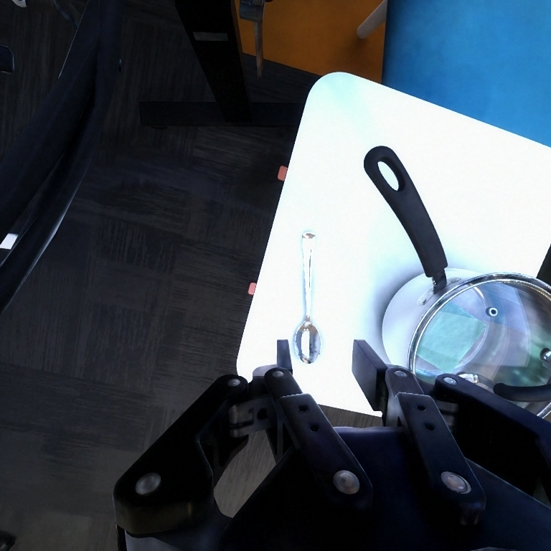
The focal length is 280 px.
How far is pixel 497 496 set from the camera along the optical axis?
0.223 ft

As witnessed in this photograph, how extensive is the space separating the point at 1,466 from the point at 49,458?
19.1 cm

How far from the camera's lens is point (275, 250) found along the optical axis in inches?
14.06

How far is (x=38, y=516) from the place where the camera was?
1.128 meters

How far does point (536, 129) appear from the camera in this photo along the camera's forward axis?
1.638 feet

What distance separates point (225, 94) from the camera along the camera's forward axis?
0.648 metres

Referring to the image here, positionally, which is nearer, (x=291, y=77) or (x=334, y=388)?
(x=334, y=388)

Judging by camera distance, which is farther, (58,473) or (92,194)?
(58,473)

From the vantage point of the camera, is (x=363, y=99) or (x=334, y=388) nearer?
(x=363, y=99)

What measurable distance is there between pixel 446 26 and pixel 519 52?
0.136 metres

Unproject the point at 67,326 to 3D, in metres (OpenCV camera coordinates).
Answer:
(-0.750, 0.183, 0.999)

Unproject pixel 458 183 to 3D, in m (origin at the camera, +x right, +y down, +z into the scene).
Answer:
(0.229, -0.116, 0.348)

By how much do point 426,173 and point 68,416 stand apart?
4.538 ft

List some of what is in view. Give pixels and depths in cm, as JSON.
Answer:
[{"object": "silver spoon", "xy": [306, 351], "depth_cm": 37.1}]

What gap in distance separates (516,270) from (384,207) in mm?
200

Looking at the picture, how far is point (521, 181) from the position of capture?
1.145 ft

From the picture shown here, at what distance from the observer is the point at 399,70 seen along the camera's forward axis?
51.0cm

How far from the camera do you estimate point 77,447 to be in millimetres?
1081
